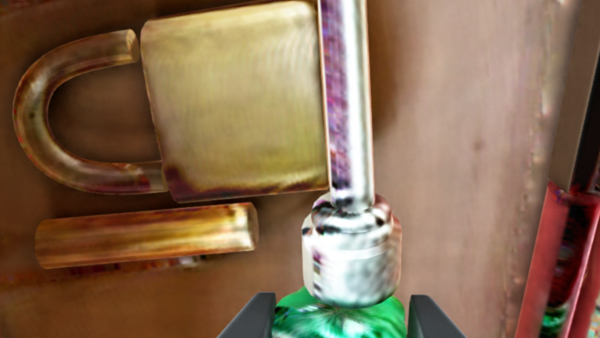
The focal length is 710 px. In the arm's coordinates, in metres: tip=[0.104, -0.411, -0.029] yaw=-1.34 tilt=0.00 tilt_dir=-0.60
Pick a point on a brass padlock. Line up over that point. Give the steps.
Brass padlock: at (241, 103)
Where the gripper would land: (342, 202)
Gap right in the image ≈ -0.018 m
Gap up in the image ≈ 0.029 m
Image right, in the arm's axes = (cos(yaw), sin(yaw)) = (cos(-1.34), sin(-1.34)) = (0.229, -0.973)
Image up, in the arm's axes = (-sin(yaw), cos(yaw)) = (0.973, 0.229)
Move = gap right * image right + gap up * image up = -0.018 * (0.229, -0.973) + 0.029 * (0.973, 0.229) = (0.024, 0.024) m
Target = tip + move = (0.104, -0.411) + (0.024, 0.024) = (0.128, -0.387) m
Distance to move = sqrt(0.024^2 + 0.024^2) = 0.034 m
Lined up before moving (within 0.02 m)? 0.034 >= 0.02, so no
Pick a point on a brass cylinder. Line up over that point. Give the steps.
Brass cylinder: at (207, 223)
Where the gripper would land: (342, 202)
Gap right in the image ≈ -0.025 m
Gap up in the image ≈ 0.001 m
Image right, in the arm's axes = (cos(yaw), sin(yaw)) = (cos(-1.34), sin(-1.34)) = (0.229, -0.973)
Image up, in the arm's axes = (-sin(yaw), cos(yaw)) = (0.973, 0.229)
Move = gap right * image right + gap up * image up = -0.025 * (0.229, -0.973) + 0.001 * (0.973, 0.229) = (-0.005, 0.025) m
Target = tip + move = (0.104, -0.411) + (-0.005, 0.025) = (0.099, -0.386) m
Distance to move = sqrt((-0.005)^2 + 0.025^2) = 0.025 m
Lined up before moving (within 0.02 m)? 0.025 >= 0.02, so no
